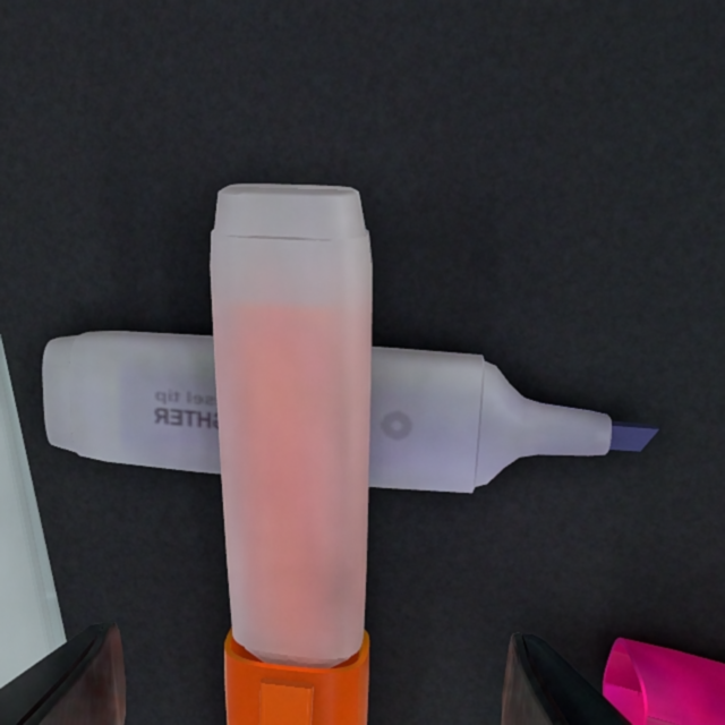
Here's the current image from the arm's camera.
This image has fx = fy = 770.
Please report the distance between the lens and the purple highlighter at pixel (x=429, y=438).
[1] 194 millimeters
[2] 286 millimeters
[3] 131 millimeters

3

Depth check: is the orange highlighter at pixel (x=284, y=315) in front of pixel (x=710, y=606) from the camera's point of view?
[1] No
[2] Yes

2

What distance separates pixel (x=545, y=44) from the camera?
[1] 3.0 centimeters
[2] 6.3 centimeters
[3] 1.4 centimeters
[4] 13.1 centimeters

4

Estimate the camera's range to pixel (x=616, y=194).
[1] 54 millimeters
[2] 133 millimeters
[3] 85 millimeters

2

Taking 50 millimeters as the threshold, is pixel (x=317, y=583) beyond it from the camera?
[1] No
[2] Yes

2

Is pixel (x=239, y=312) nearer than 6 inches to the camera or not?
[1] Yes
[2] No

1

